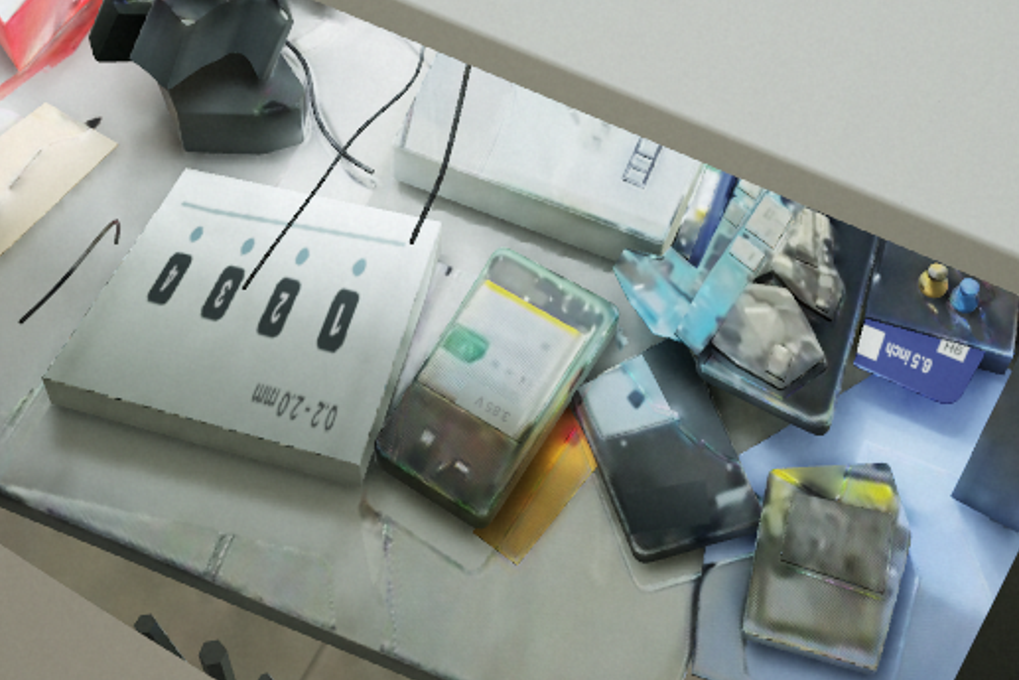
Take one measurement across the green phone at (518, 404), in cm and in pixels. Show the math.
True size ≈ 10.7 cm
Endpoints: (431, 350), (591, 450)
Size in pixels = √((591 − 431)² + (450 − 350)²) = 189 px
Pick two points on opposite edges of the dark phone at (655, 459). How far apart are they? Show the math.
True size ≈ 7.7 cm
Endpoints: (603, 482), (725, 429)
Size in pixels = √((725 − 603)² + (482 − 429)²) = 133 px
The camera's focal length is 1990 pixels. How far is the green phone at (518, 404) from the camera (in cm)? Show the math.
Depth = focal length × true size / size in pixels = 1990 × 10.7 / 189 = 112.7 cm
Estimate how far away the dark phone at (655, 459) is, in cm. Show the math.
Depth = focal length × true size / size in pixels = 1990 × 7.7 / 133 = 115.2 cm
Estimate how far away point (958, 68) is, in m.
0.575
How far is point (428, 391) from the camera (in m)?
1.127
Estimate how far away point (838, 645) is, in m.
1.059
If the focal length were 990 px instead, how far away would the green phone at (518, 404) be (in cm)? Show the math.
Depth = focal length × true size / size in pixels = 990 × 10.7 / 189 = 56.0 cm
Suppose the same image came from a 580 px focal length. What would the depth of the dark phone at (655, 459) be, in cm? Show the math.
Depth = focal length × true size / size in pixels = 580 × 7.7 / 133 = 33.6 cm
